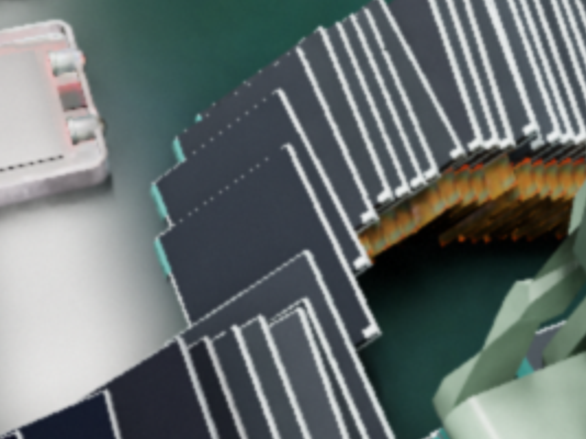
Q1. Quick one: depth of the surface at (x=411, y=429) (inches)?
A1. roughly 13.2 inches

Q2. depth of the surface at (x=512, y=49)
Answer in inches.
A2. roughly 14.6 inches

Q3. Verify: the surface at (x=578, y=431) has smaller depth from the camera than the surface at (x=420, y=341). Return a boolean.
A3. true

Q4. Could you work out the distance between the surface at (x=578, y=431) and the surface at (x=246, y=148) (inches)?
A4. roughly 6.9 inches

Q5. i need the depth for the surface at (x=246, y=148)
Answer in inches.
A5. roughly 14.5 inches

